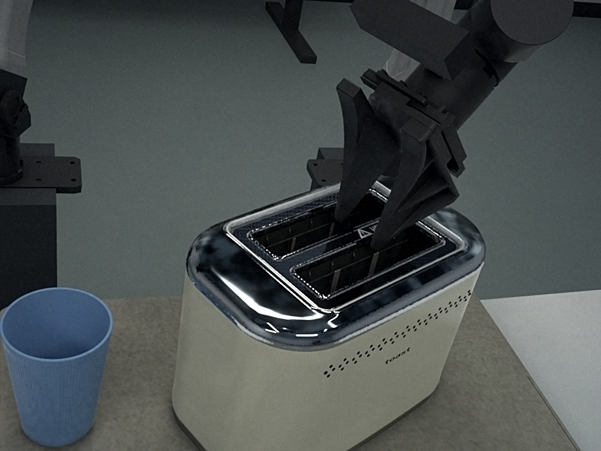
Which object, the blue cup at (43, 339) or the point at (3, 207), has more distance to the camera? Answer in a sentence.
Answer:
Of the blue cup at (43, 339) and the point at (3, 207), the camera is farther from the point at (3, 207).
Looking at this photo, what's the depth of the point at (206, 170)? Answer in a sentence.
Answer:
Along the camera's viewing axis, the point at (206, 170) is 253.2 cm out.
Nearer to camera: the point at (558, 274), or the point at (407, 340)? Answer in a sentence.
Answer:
Depth-wise, of the point at (558, 274) and the point at (407, 340), the nearer is the point at (407, 340).
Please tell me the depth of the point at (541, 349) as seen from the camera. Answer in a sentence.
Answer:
As far as I can tell, the point at (541, 349) is 89.9 cm from the camera.
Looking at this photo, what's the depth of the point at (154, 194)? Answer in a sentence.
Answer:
Looking through the camera, the point at (154, 194) is about 236.8 cm away.
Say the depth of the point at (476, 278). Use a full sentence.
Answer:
The distance from the camera to the point at (476, 278) comes out to 65.7 cm.
